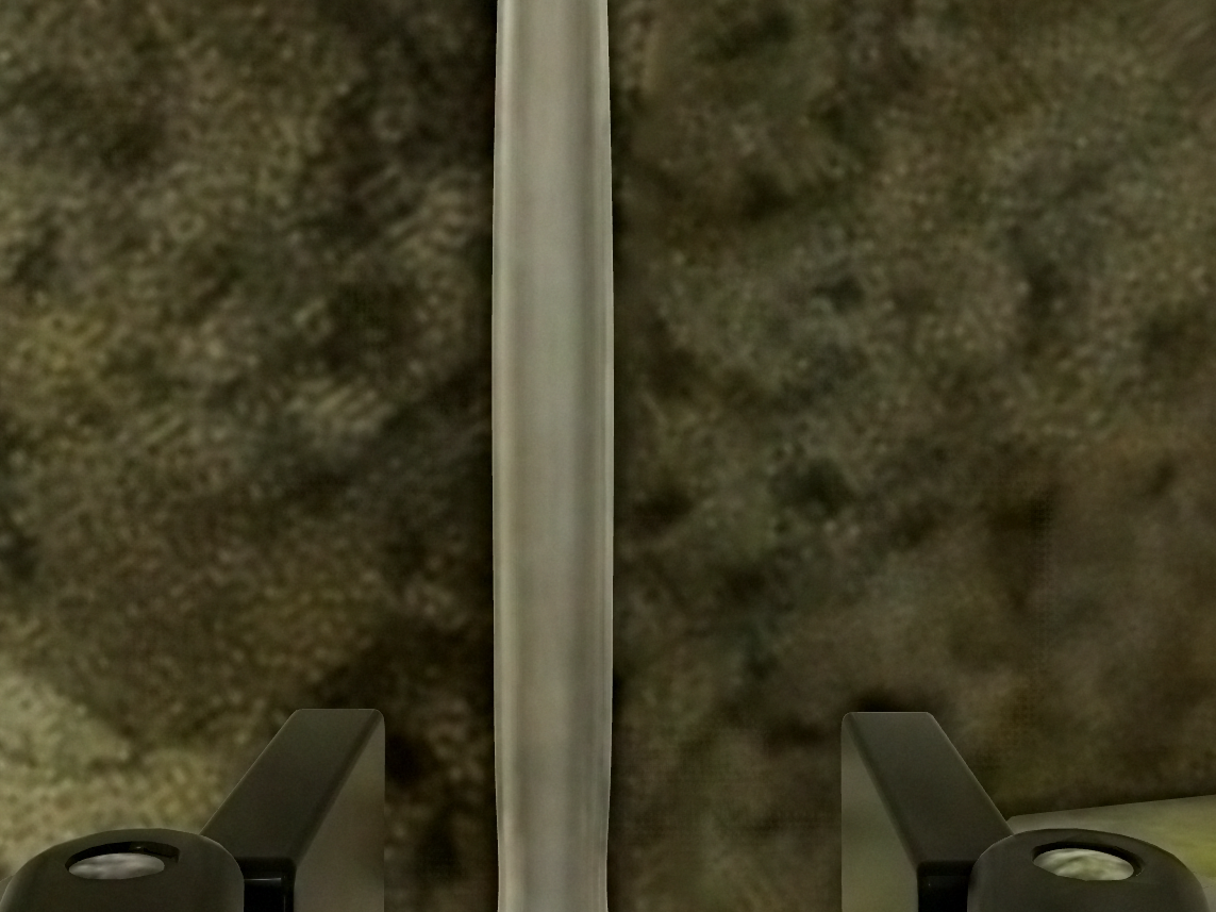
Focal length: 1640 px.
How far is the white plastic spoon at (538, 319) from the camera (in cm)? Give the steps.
Actual span ~ 1.1 cm
Opposite edges: (492, 319), (613, 319)
Span in the image = 613 - 492 = 121 px
Distance = focal length * actual span / span in the image = 1640 * 1.1 / 121 = 14.9 cm
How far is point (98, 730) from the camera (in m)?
0.149
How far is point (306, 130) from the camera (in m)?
0.151
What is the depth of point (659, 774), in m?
0.150
